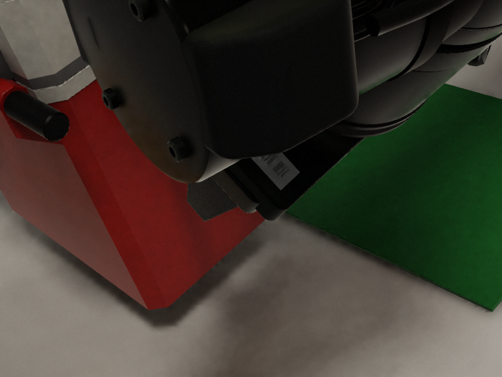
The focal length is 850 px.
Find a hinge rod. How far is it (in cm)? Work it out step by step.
Location: (48, 124)
Endpoints: (29, 128), (43, 102)
Size in the image = √((43 - 29)² + (128 - 102)²) = 30 px
Actual size ≈ 1.2 cm
Distance from the camera = focal length · actual size / size in the image = 850 · 1.2 / 30 = 34.0 cm
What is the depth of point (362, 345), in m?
0.43
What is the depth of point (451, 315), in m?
0.43
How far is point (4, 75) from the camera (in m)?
0.36
